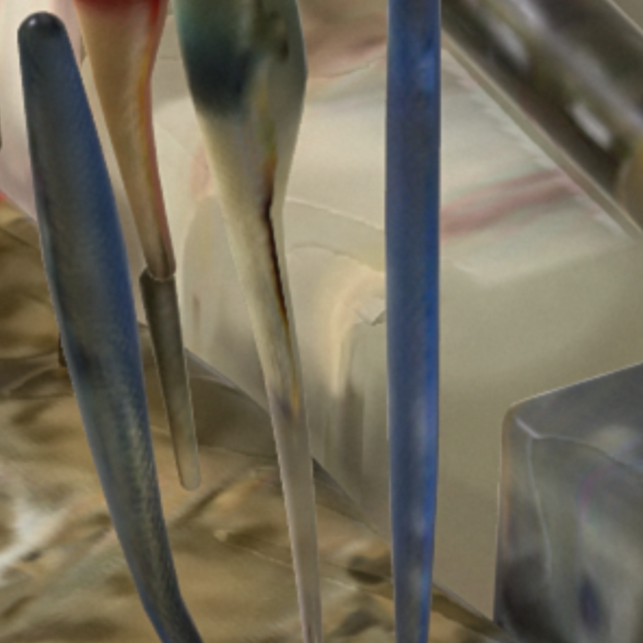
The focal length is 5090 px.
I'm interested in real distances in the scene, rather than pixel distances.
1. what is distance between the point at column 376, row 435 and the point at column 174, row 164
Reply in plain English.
I'd say 56 millimeters.
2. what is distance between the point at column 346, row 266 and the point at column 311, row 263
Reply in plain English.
I'd say 5 millimeters.
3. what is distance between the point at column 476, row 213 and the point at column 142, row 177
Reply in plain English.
I'd say 80 millimeters.
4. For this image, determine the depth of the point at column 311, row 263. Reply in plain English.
Its depth is about 625 millimeters.
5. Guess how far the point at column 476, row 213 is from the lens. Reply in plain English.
Around 636 millimeters.
